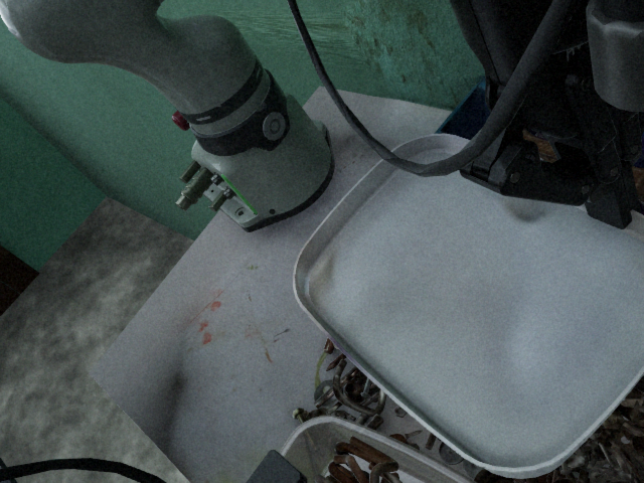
Operator: Which is closer to where the photo was taken from, the bent rusty bolt at <339, 458> or the spot at pixel <306, 398>? Use a full sentence.
Robot: Of the two, the bent rusty bolt at <339, 458> and the spot at pixel <306, 398>, the one nearest the camera is the bent rusty bolt at <339, 458>.
Operator: What's the range from the camera to the spot at pixel <251, 377>? Use a full sentence.
Robot: Measured from the camera, the spot at pixel <251, 377> is 66.1 centimeters away.
Operator: Say the depth of the spot at pixel <479, 324>. Use a full sentence.
Robot: Measured from the camera, the spot at pixel <479, 324> is 31.4 centimeters away.
Operator: Give the 3D distance separating the spot at pixel <319, 100> and the bent rusty bolt at <339, 458>. Use a full sentence.
Robot: The vector from the spot at pixel <319, 100> to the bent rusty bolt at <339, 458> has a length of 57.0 centimeters.
Operator: is the spot at pixel <319, 100> nearer to camera compared to the spot at pixel <553, 110>
Robot: no
Operator: Depth of the spot at pixel <386, 112> from the viewer? Use a full sentence.
Robot: The spot at pixel <386, 112> is at a depth of 81.8 centimeters.
Operator: The spot at pixel <564, 301> is how far from the camera? Use a full sentence.
Robot: The spot at pixel <564, 301> lies at roughly 29.9 centimeters from the camera.
Operator: What is the direct line distance between the spot at pixel <479, 324> and the spot at pixel <251, 377>? Use a full sentence.
Robot: The segment joining the spot at pixel <479, 324> and the spot at pixel <251, 377> has a length of 40.0 centimeters.
